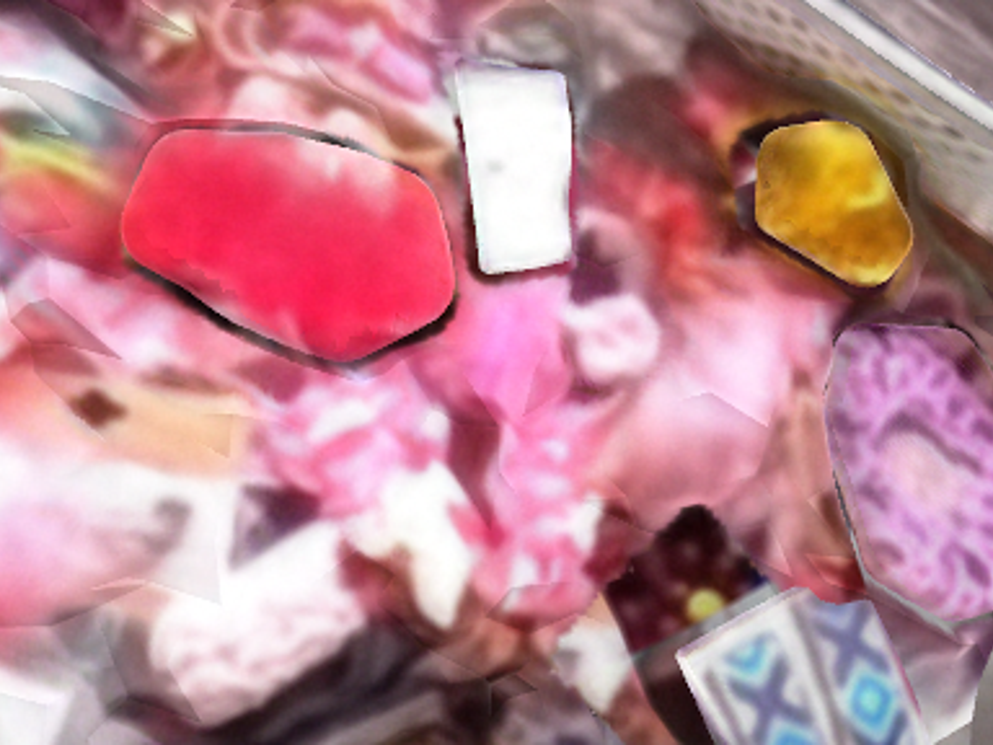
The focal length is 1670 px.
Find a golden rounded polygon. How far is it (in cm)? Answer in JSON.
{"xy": [833, 208], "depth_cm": 52.2}
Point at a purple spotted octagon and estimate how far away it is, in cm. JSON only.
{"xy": [945, 453], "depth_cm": 53.7}
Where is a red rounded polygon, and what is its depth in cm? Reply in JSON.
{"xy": [190, 221], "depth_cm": 46.0}
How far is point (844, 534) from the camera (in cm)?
48.8
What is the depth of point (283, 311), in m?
0.46
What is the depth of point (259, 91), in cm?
49.1
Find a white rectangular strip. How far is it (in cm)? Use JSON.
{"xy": [518, 109], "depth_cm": 53.9}
